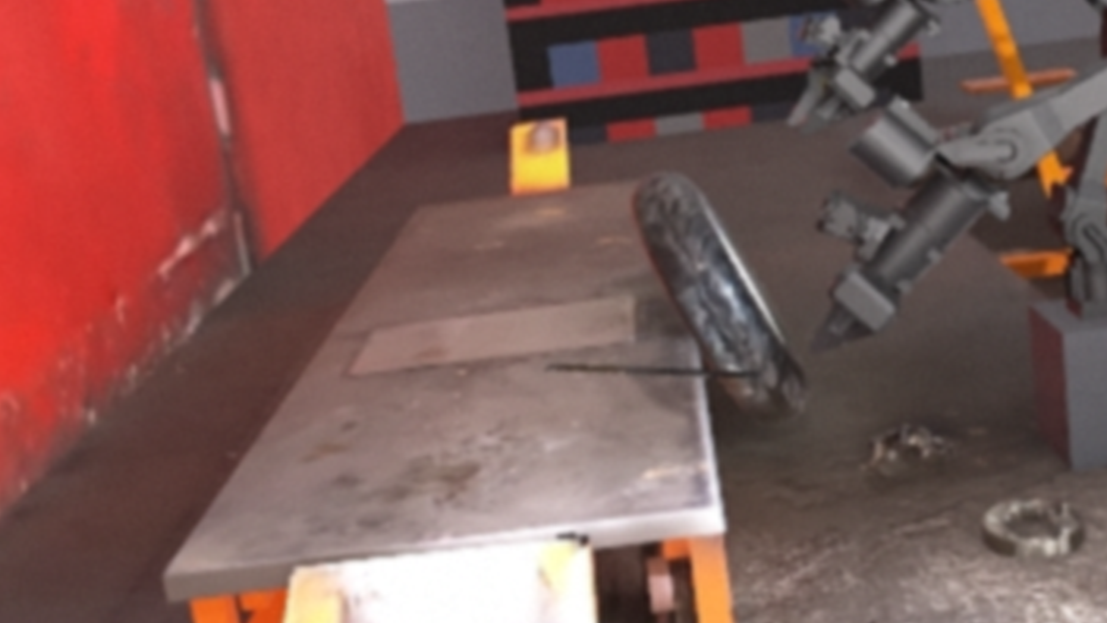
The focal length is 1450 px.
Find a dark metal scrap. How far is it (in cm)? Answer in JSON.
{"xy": [919, 445], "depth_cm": 193.2}
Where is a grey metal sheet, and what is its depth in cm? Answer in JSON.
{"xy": [580, 335], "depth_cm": 202.5}
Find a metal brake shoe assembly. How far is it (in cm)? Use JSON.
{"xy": [989, 530], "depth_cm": 165.9}
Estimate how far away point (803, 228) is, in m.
3.311
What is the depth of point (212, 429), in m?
2.410
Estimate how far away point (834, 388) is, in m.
2.246
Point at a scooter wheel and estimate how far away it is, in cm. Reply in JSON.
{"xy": [718, 275], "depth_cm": 192.4}
